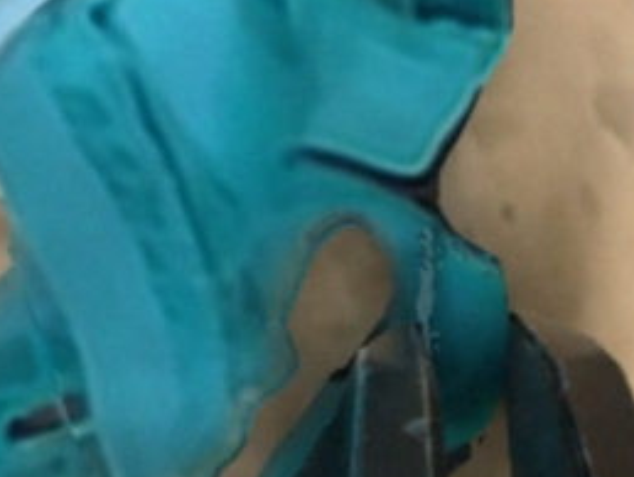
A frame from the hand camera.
Where along the depth axis is pixel (82, 217), counting from the camera (cm)? Roughly is fine. Number only.
Answer: 10
Tell me how far into the scene pixel (251, 11) sits, measured from the camera. (in cm) Roughly is fine. Number only.
Answer: 9
Distance, pixel (251, 11) to pixel (151, 448) (cm)? Roughly is fine. Number only.
Answer: 6
How far off is pixel (151, 448) from whoever took this picture (cm)? Roughly is fine. Number only.
Answer: 11
Compute the depth of pixel (325, 114) in camera coordinates. (in cm) Roughly is fine. Number only.
Answer: 10
distance pixel (269, 220) and pixel (82, 217)
(in cm) Roughly is fine. Number only.
Answer: 2
